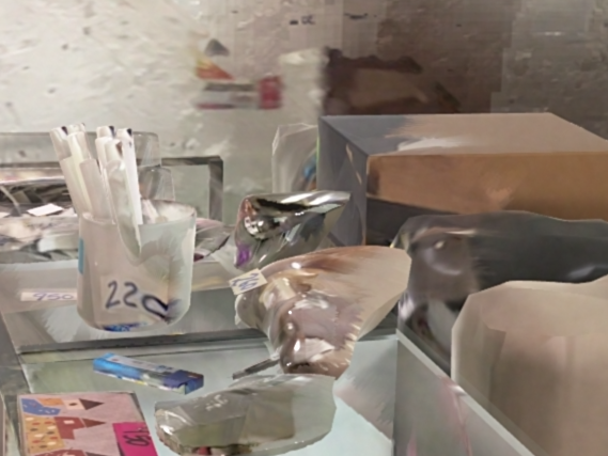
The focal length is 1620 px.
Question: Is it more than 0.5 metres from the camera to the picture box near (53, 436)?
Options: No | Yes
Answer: Yes

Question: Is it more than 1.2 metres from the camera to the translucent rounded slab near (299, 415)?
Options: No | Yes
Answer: No

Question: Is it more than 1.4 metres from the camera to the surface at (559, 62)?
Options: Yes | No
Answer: Yes

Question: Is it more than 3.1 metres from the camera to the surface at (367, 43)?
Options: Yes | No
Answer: No

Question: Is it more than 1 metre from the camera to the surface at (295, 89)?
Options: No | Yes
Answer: Yes

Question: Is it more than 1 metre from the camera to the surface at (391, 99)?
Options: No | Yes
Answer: Yes

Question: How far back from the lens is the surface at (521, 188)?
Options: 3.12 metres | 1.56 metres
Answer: 1.56 metres

